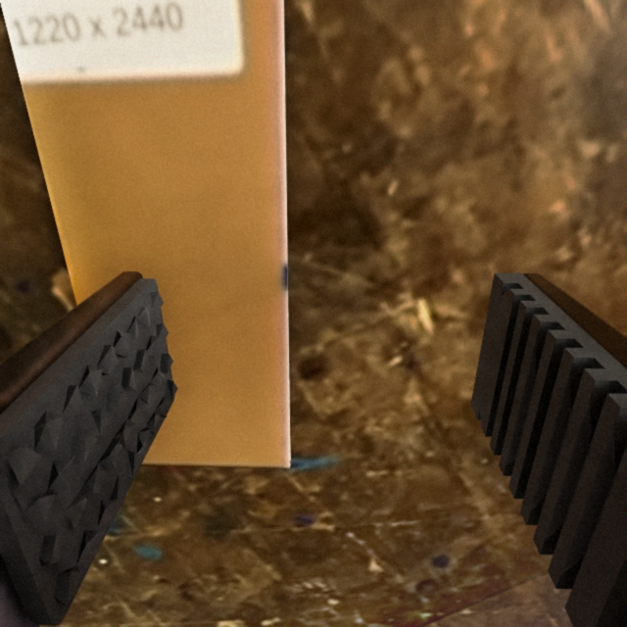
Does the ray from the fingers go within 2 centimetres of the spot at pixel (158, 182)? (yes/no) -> No.
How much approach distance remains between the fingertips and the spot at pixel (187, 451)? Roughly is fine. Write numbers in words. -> Three centimetres.
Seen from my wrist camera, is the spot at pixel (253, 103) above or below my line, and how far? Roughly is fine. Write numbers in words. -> Up three centimetres.
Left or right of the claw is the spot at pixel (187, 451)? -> Left.
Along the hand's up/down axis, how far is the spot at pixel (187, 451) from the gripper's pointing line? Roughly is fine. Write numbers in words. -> Down five centimetres.
